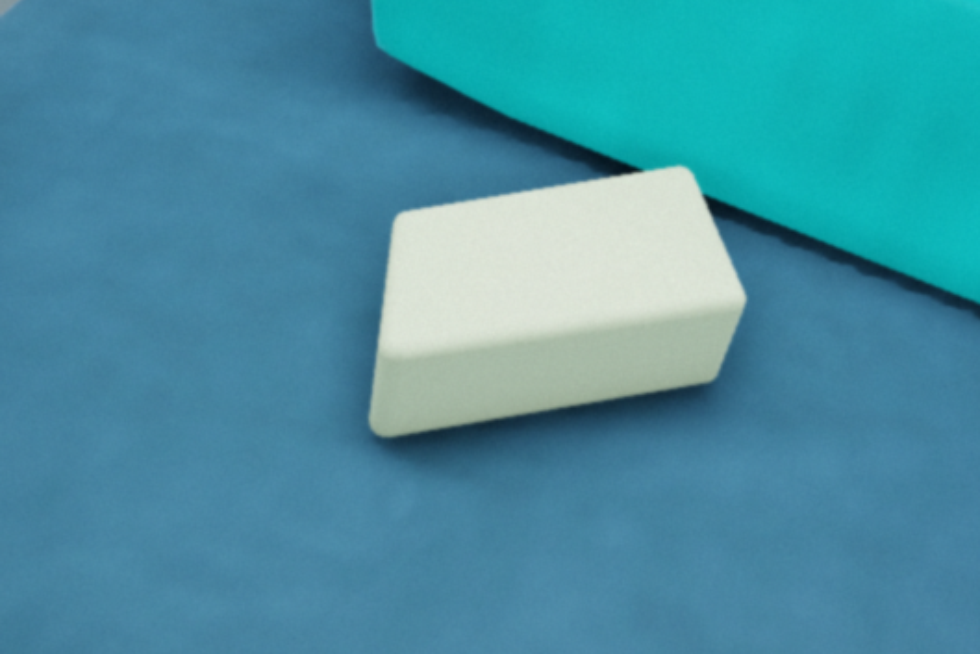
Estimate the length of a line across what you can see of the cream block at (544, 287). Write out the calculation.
Physical span: about 2.7 cm
Opposite edges: (528, 191), (565, 407)
Span in pixels = sqrt((565 - 528)^2 + (407 - 191)^2) = 219 px
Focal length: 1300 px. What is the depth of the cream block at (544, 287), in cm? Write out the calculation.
Depth = focal length * physical span / span in pixels = 1300 * 2.7 / 219 = 16.0 cm
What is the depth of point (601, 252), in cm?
15.7
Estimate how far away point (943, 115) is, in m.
0.176
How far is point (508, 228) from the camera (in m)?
0.157
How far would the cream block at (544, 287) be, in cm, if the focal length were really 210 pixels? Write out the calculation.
Depth = focal length * physical span / span in pixels = 210 * 2.7 / 219 = 2.6 cm
